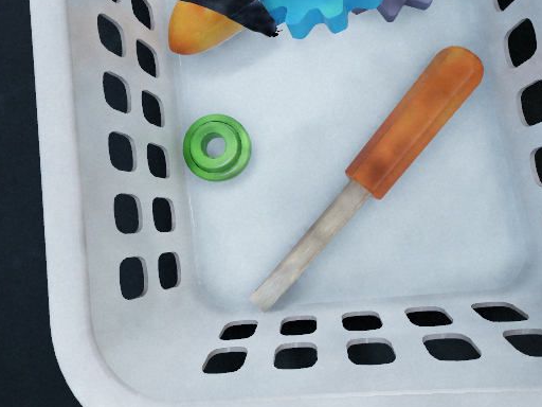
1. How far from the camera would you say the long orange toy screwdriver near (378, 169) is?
25.2 centimeters
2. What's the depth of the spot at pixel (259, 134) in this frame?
27.6 centimeters
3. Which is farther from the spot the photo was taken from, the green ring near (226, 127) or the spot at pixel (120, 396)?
the green ring near (226, 127)
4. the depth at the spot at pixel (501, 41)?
24.8 centimeters
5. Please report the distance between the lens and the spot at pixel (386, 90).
27.2 centimeters
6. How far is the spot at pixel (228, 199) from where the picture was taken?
27.6 centimeters
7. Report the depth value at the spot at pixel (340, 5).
18.7 centimeters
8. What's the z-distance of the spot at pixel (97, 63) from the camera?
19.9 centimeters
